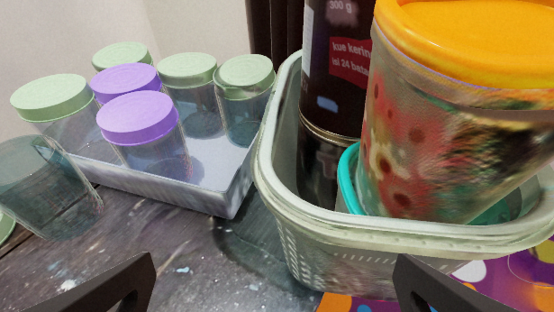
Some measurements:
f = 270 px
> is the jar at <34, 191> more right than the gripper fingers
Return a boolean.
False
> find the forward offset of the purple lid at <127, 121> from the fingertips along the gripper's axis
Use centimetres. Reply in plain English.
Projected onto the approach axis, the distance from the fingertips to the purple lid at <127, 121> comes to 24.1 cm.
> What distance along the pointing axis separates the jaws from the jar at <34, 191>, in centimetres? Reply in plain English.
In the pointing direction, the distance still to close between the jaws and the jar at <34, 191> is 17.2 cm.
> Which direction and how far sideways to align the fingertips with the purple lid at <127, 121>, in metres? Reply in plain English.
The lateral move that lines the hand up with the purple lid at <127, 121> is 0.179 m to the left.
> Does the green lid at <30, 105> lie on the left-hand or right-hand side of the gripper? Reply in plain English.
Relative to the end effector, the green lid at <30, 105> falls on the left.
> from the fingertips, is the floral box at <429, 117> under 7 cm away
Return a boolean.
False
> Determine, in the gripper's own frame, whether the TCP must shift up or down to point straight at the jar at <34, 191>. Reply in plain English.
For pointing at the jar at <34, 191>, the required vertical shift in the gripper's own frame is down.
